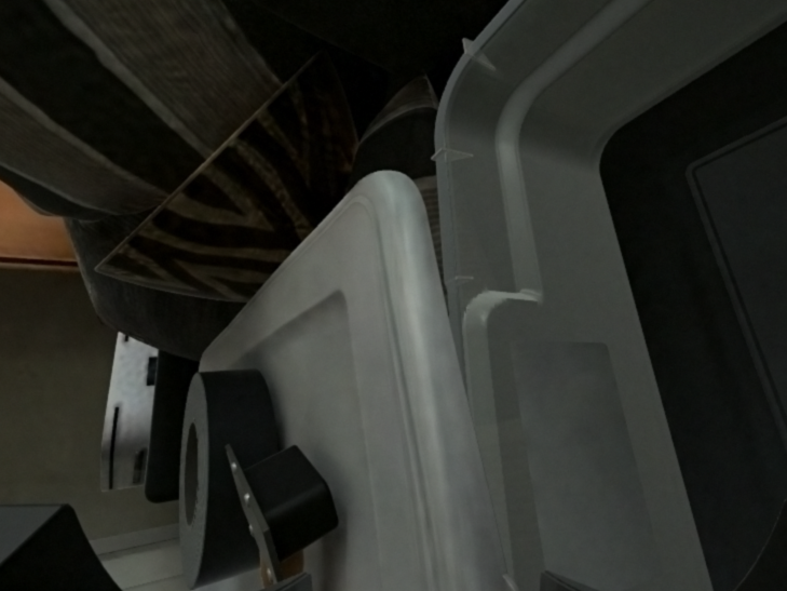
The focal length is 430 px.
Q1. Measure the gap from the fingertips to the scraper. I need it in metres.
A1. 0.104 metres.

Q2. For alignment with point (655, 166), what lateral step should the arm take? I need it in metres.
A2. About 0.137 metres to the right, I think.

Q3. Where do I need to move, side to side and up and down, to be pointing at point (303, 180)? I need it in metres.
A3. Slide 0.097 metres to the left and 0.108 metres up.

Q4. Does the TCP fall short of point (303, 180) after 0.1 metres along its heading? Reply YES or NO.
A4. YES

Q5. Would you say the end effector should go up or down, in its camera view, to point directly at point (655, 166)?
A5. Up, in its own frame.

